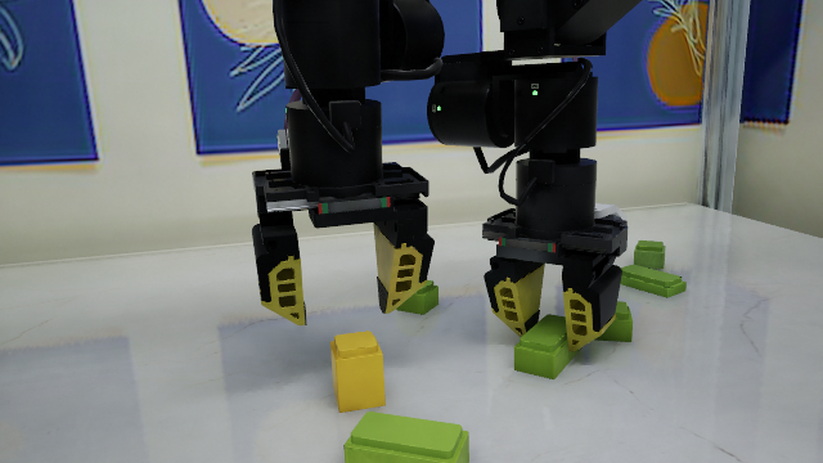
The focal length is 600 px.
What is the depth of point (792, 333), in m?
0.495
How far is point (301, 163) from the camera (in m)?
0.355
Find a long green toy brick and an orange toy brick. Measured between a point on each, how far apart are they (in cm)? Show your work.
Long green toy brick: pixel (542, 350), depth ≈ 43.8 cm
Orange toy brick: pixel (359, 381), depth ≈ 40.0 cm
Offset across the image ≈ 13.0 cm
Depth offset = 43.8 - 40.0 = 3.8 cm
Total distance = sqrt(offset across the image^2 + depth offset^2) = sqrt(13.0^2 + 3.8^2) = 13.5 cm
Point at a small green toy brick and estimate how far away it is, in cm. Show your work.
Position in the image: (651, 260)
Edges: (634, 253), (664, 255)
Size in the image = sqrt((664 - 634)^2 + (255 - 253)^2) = 30 px
Real size ≈ 3.2 cm
Depth = focal length * real size / size in the image = 600 * 3.2 / 30 = 64.0 cm
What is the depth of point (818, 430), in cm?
36.2
